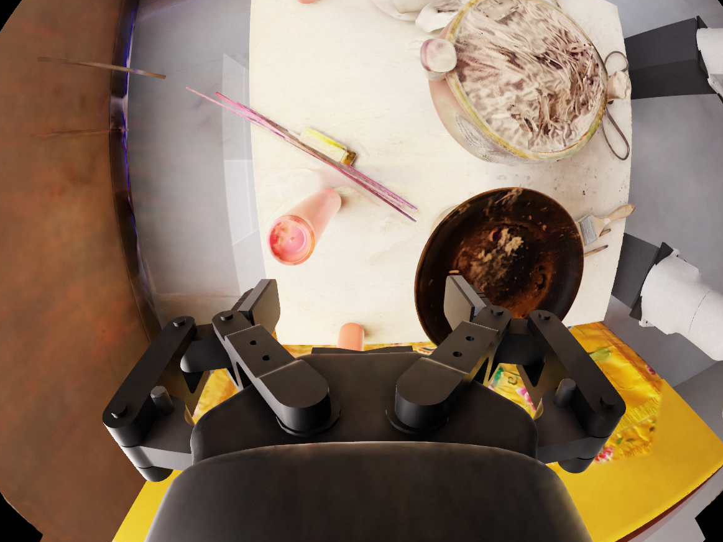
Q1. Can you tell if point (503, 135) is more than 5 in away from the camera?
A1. yes

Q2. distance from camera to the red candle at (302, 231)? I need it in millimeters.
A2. 217 mm

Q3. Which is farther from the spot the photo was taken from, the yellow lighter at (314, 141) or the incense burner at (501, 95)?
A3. the yellow lighter

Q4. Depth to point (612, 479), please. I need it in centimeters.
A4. 33.0 cm

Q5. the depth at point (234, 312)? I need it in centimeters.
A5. 10.8 cm

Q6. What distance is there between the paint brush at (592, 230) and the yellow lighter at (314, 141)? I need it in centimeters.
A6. 43.1 cm

